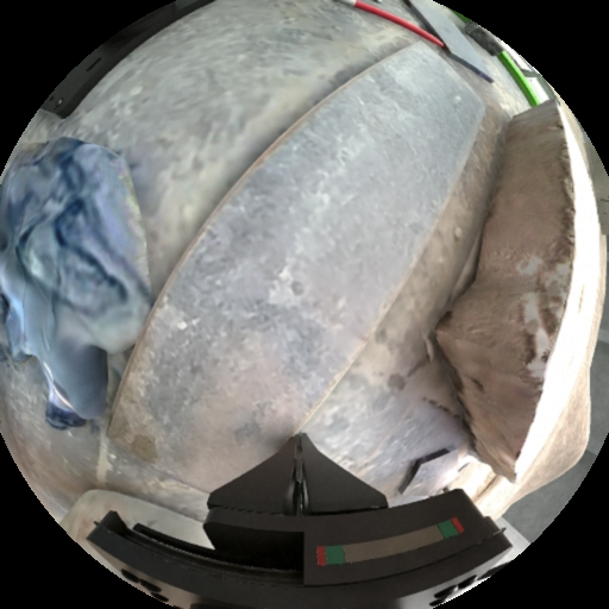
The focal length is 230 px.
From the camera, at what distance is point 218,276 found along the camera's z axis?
3.47 inches

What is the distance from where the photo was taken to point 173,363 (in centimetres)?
8.9

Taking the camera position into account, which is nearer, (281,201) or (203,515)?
(281,201)

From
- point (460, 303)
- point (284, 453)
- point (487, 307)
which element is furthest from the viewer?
point (460, 303)

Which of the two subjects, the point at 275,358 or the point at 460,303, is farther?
the point at 460,303

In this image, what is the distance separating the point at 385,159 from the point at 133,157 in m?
0.131

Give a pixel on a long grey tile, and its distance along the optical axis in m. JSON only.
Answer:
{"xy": [377, 167], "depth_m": 0.095}

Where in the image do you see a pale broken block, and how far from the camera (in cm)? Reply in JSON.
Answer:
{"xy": [501, 390], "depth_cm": 8.6}

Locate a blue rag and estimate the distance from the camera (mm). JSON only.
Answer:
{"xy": [86, 193], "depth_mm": 58}

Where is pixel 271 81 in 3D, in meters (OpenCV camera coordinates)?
(-0.019, -0.126, 0.083)

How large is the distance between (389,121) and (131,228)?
0.142 metres

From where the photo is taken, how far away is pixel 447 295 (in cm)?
12.8

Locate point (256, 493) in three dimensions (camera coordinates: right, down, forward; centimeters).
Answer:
(-1.3, 5.1, 4.6)

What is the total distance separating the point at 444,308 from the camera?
129 millimetres

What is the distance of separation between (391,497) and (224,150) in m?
0.308

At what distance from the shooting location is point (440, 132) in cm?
10.0

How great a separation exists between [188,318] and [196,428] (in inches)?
2.32

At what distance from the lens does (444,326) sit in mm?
119

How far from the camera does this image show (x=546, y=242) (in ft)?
0.238

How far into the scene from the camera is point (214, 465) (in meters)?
0.101
